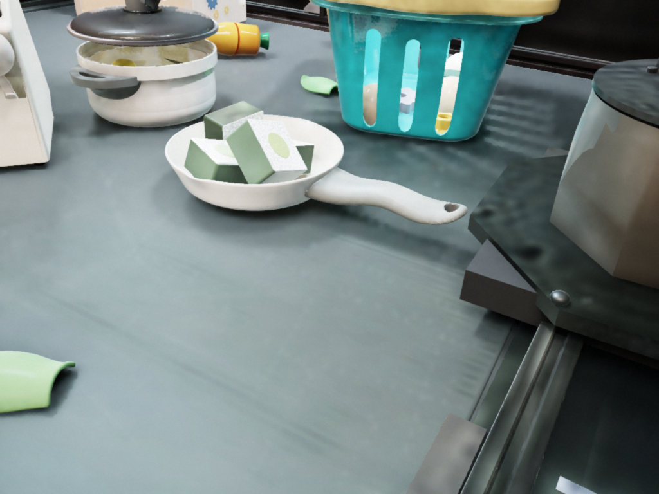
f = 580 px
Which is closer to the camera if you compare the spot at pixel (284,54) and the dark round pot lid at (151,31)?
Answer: The dark round pot lid at (151,31)
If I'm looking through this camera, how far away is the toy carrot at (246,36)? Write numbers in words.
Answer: Six hundred seventy-three millimetres
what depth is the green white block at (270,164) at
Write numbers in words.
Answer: Three hundred forty-one millimetres
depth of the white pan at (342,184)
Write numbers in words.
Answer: Three hundred sixty millimetres
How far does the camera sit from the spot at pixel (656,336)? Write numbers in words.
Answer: Two hundred thirty-seven millimetres
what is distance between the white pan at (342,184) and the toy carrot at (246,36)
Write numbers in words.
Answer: Three hundred eighty-nine millimetres
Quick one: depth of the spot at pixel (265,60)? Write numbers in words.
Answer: Six hundred eighty-six millimetres
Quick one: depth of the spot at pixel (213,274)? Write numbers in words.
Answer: Three hundred twenty millimetres
